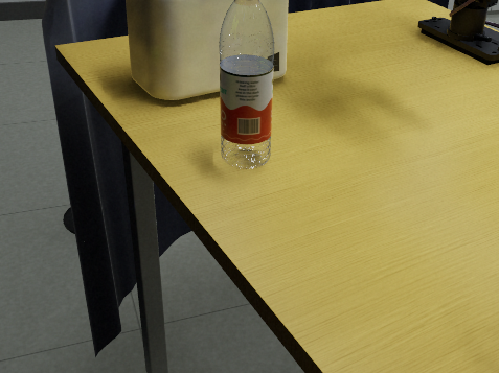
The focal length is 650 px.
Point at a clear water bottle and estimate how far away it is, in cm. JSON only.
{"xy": [244, 42], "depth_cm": 70.4}
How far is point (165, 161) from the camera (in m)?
0.797
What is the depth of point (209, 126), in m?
0.881
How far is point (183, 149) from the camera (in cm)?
82.4
